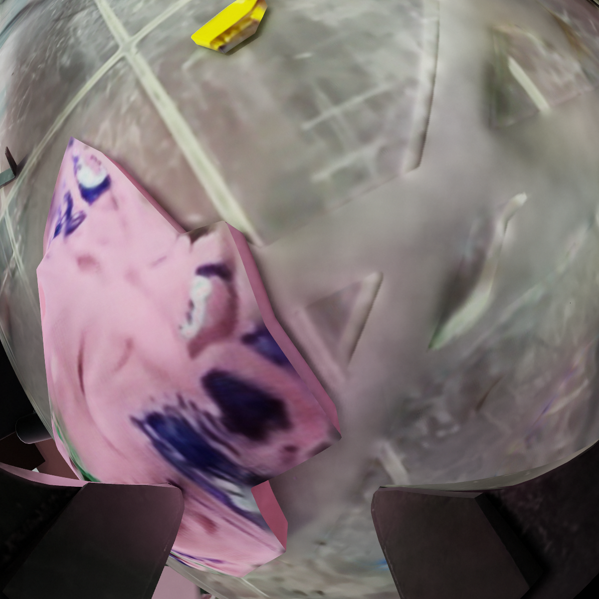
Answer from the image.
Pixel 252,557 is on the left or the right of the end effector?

Left

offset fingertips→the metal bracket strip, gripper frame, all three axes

Left: 7.9 inches, then up: 5.3 inches, then forward: 3.0 inches

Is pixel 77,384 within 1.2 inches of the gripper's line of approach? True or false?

False

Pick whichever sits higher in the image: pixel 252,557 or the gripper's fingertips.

The gripper's fingertips

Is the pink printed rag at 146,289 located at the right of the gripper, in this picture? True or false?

False

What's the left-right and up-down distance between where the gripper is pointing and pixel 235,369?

Left: 0.4 inches, then up: 1.5 inches

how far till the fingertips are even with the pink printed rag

0.8 inches

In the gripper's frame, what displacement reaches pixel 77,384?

Left: 2.8 inches, then up: 1.1 inches, then forward: 0.4 inches

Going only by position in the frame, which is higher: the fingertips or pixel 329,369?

Pixel 329,369

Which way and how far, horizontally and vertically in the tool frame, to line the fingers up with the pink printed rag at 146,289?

Left: 1.7 inches, then up: 2.4 inches

